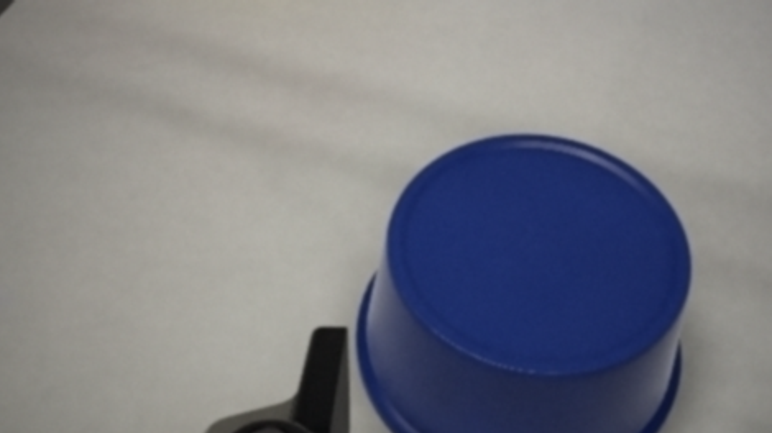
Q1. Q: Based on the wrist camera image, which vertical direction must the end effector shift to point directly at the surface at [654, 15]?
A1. up

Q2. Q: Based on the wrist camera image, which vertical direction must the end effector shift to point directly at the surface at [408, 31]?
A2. up

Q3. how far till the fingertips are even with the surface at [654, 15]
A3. 13.9 centimetres

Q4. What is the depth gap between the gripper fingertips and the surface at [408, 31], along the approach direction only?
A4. 13.1 centimetres

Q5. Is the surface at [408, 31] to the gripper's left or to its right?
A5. left

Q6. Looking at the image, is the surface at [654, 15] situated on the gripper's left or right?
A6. right

